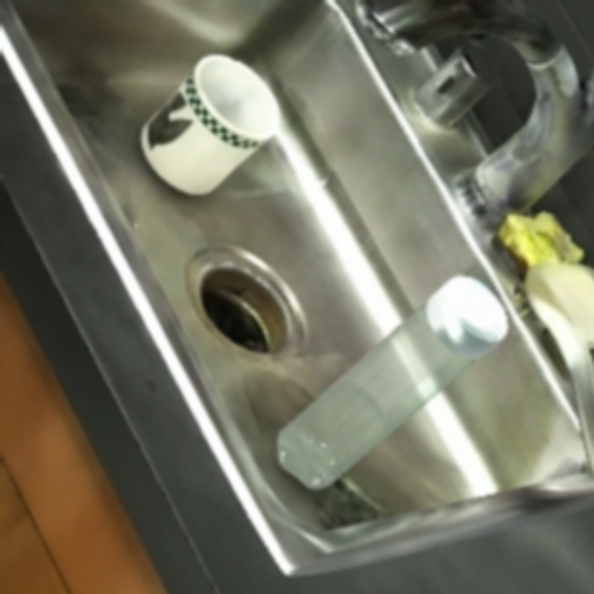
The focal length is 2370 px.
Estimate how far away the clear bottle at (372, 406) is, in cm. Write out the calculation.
True size ~ 5.6 cm
Edge pixels: (344, 374), (393, 430)
Size in the image = sqrt((393 - 344)**2 + (430 - 374)**2) = 74 px
Distance = focal length * true size / size in the image = 2370 * 5.6 / 74 = 179.4 cm
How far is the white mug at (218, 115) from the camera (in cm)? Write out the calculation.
True size ~ 11.3 cm
Edge pixels: (159, 175), (258, 76)
Size in the image = sqrt((258 - 159)**2 + (175 - 76)**2) = 140 px
Distance = focal length * true size / size in the image = 2370 * 11.3 / 140 = 191.3 cm
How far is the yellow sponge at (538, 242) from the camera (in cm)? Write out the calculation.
True size ~ 5.7 cm
Edge pixels: (509, 267), (560, 226)
Size in the image = sqrt((560 - 509)**2 + (267 - 226)**2) = 65 px
Distance = focal length * true size / size in the image = 2370 * 5.7 / 65 = 207.8 cm
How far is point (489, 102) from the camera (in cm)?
206.4
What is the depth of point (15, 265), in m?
1.58
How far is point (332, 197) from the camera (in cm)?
201.1
